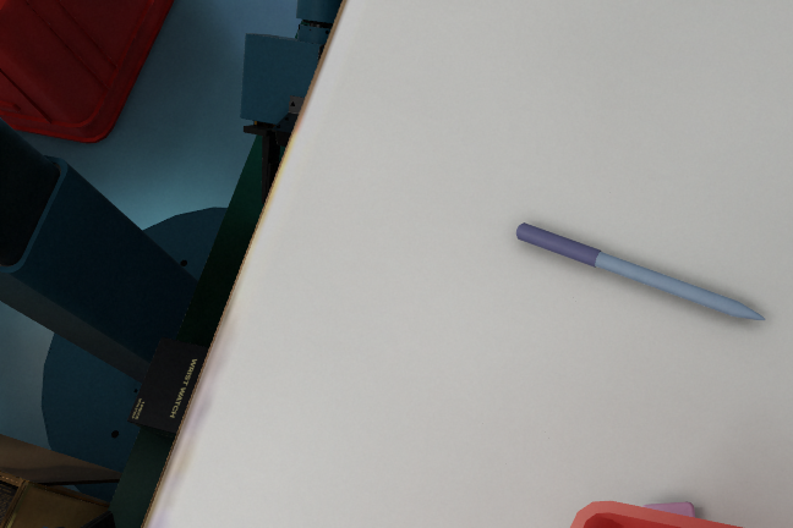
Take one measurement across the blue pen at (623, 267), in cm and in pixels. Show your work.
Real size ≈ 14.3 cm
Endpoints: (516, 229), (764, 319)
Apparent size = √((764 - 516)² + (319 - 229)²) = 264 px
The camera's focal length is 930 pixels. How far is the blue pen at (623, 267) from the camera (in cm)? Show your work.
Distance from the camera = focal length × real size / apparent size = 930 × 14.3 / 264 = 50.4 cm
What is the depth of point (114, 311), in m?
1.165
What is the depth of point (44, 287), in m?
1.038
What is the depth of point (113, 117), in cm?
212.1
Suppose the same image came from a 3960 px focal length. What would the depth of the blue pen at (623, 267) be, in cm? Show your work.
Distance from the camera = focal length × real size / apparent size = 3960 × 14.3 / 264 = 214.5 cm
